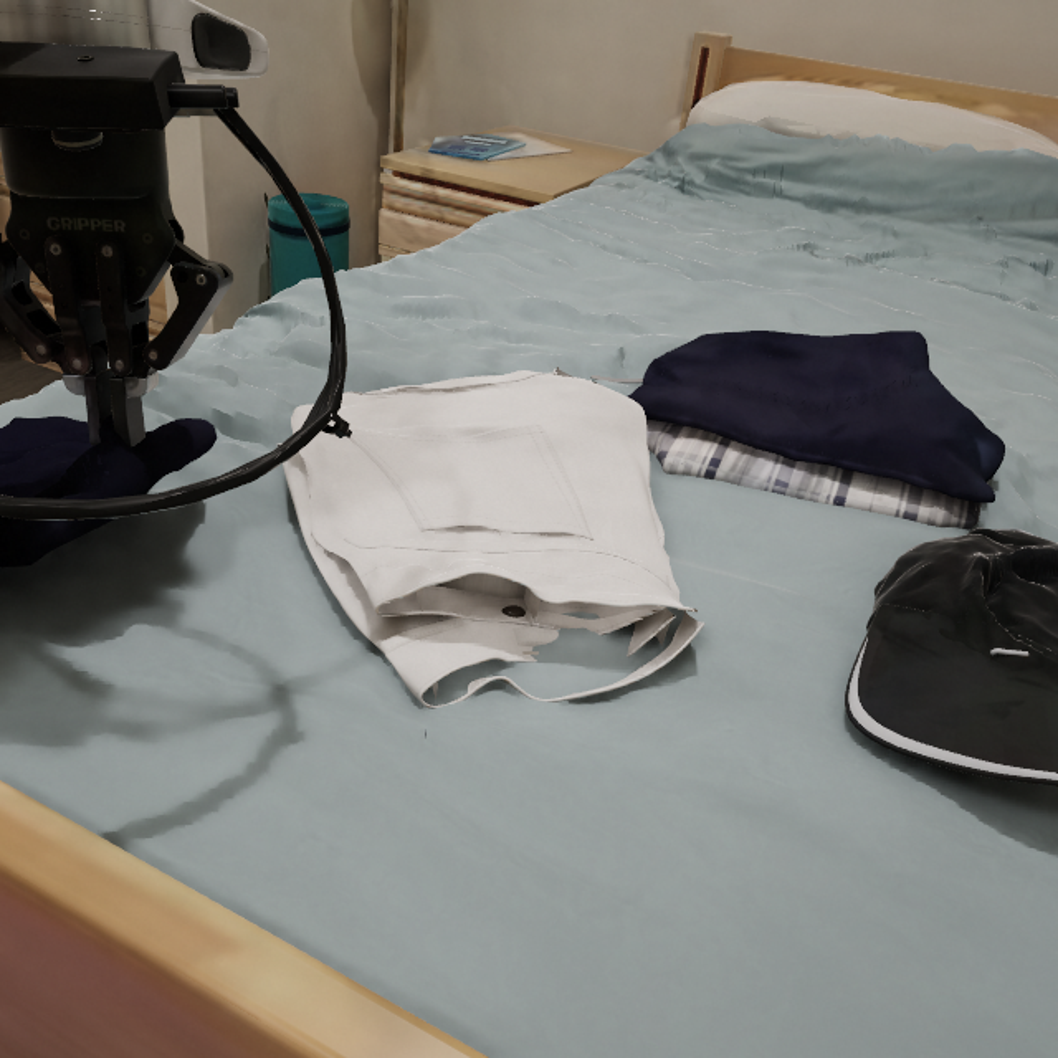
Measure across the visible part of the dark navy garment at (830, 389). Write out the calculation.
Actual size ≈ 27.1 cm
Edge pixels: (666, 352), (986, 426)
Size in the image = √((986 − 666)² + (426 − 352)²) = 328 px
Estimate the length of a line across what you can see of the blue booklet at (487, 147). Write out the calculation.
Actual size ≈ 21.0 cm
Edge pixels: (431, 147), (525, 147)
Size in the image = 525 − 431 = 94 px
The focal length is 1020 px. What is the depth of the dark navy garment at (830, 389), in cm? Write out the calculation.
Depth = focal length × actual size / size in the image = 1020 × 27.1 / 328 = 84.3 cm
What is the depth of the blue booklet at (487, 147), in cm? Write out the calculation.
Depth = focal length × actual size / size in the image = 1020 × 21.0 / 94 = 227.9 cm
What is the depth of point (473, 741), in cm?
50.3
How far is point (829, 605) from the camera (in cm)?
65.9
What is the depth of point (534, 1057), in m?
0.368
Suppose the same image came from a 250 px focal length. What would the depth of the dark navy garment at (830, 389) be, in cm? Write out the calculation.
Depth = focal length × actual size / size in the image = 250 × 27.1 / 328 = 20.7 cm
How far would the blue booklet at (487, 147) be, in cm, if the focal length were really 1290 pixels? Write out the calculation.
Depth = focal length × actual size / size in the image = 1290 × 21.0 / 94 = 288.2 cm
